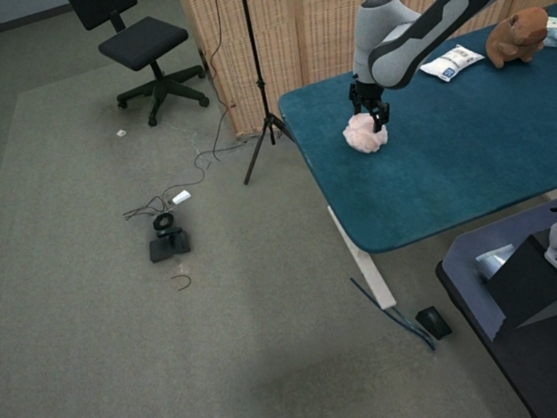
**Question:** Would you say the black tripod stand at <260, 82> is behind the brown plush toy at <530, 35>, depth-wise, from the camera's view?
**Answer:** yes

**Question:** am i right that the office chair at <150, 32> is further from camera than the white tissue pack at <438, 66>
**Answer:** yes

**Question:** How far off is the spot at pixel <188, 247> from whoever took this picture?
**Answer:** 178 cm

**Question:** The white tissue pack at <438, 66> from the spot at pixel <463, 27>, distance?
**Answer:** 79 cm

**Question:** If I'm looking through this camera, how far away is the spot at pixel <463, 27>?
**Answer:** 171 cm

**Question:** Give me the depth of the spot at pixel <439, 199>.
**Answer:** 89 cm

**Question:** Report the point-to-point distance between the black tripod stand at <260, 82> and the office chair at <150, 32>.
**Answer:** 108 cm

